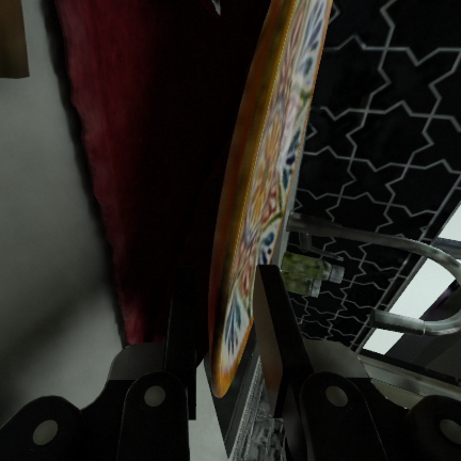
Lateral offset direction of the point at column 317, row 45 relative to the TCP: left or right?
Right
How far back from the lens is the point at column 317, row 45? Use mm.
234 mm
The point at column 156, row 298 is on the left or the right of the end effector?
Left
What's the distance from the claw tips to the point at column 313, row 80? Use mm.
242 mm
Forward gap along the tool axis between gripper tips and the point at column 156, row 298? Use mm.
14 mm
